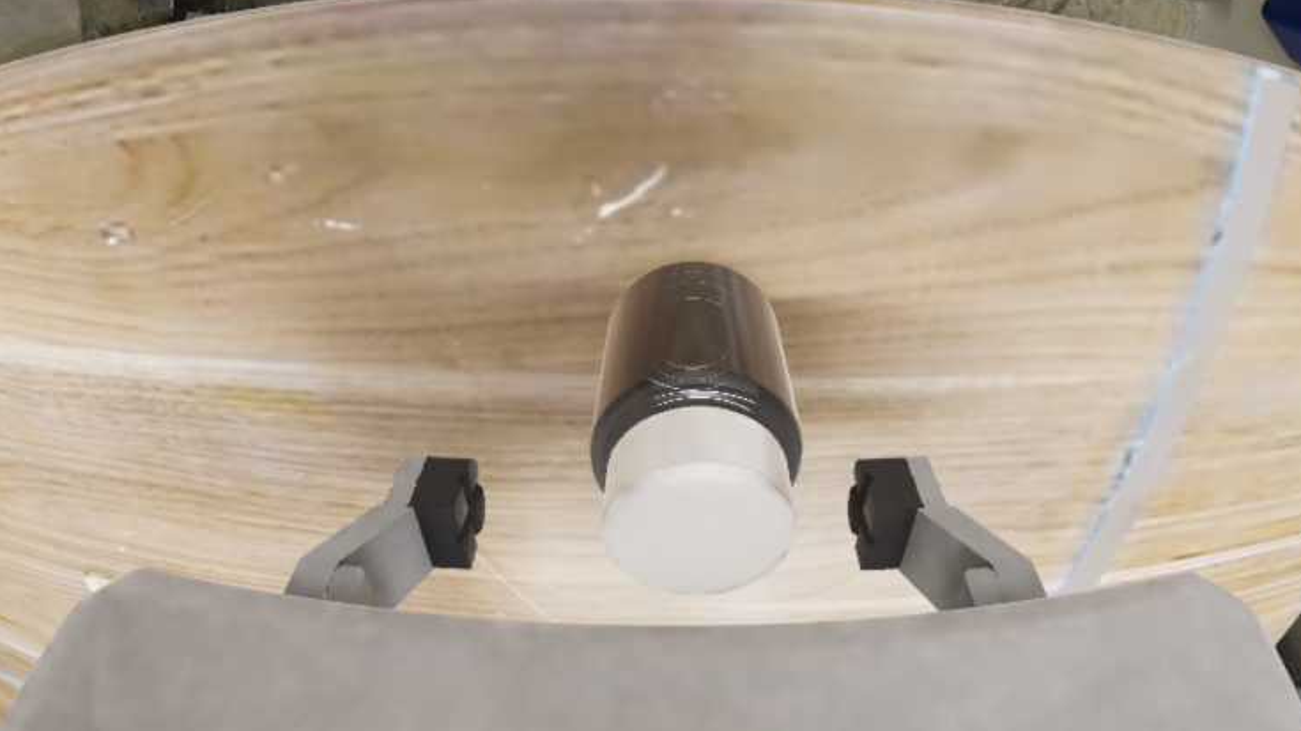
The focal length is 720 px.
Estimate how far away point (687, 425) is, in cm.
13.3
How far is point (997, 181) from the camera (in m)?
0.18
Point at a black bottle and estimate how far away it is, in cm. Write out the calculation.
Position in the image: (692, 305)
Edges: (600, 378), (787, 371)
Size in pixels = √((787 − 600)² + (378 − 371)²) = 187 px
Real size ≈ 4.2 cm
Distance from the camera = focal length × real size / size in pixels = 720 × 4.2 / 187 = 16.2 cm
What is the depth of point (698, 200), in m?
0.18
